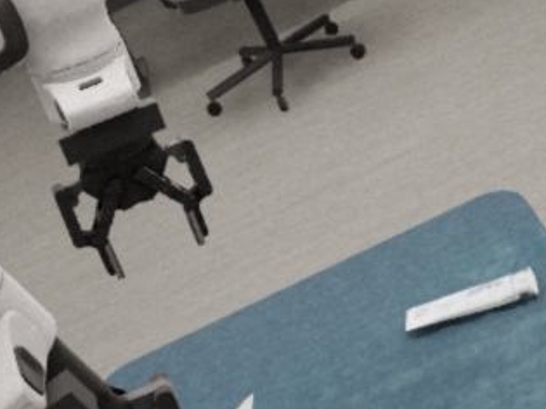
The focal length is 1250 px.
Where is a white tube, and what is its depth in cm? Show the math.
Pixel: (472, 300)
Endpoints: (405, 323), (514, 287)
Apparent size = √((514 - 405)² + (323 - 287)²) = 115 px
Physical size ≈ 15.5 cm
Distance = focal length × physical size / apparent size = 1250 × 15.5 / 115 = 168.5 cm
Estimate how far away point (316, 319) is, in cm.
177.2
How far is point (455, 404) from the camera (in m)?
1.490
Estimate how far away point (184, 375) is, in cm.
179.0
